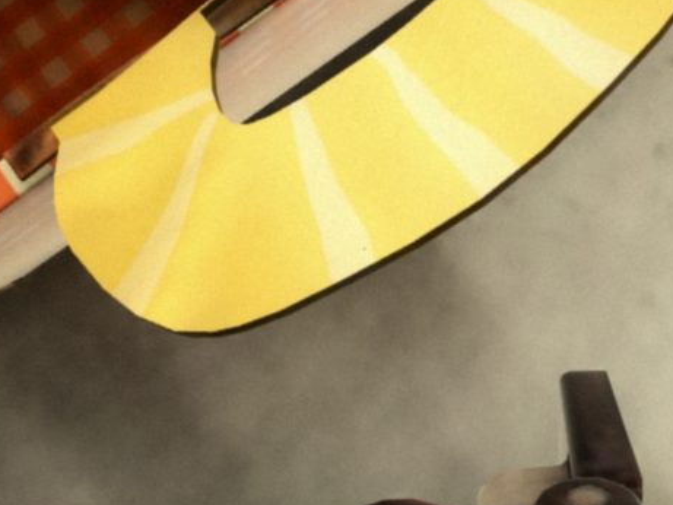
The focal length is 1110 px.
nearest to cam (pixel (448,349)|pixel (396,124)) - Pixel (396,124)
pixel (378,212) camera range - 11.1 centimetres
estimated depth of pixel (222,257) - 11.5 centimetres
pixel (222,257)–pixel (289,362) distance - 11.2 centimetres
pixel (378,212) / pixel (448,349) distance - 11.4 centimetres
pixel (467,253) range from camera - 22.3 centimetres
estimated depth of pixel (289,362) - 22.5 centimetres
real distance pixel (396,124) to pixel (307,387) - 11.7 centimetres
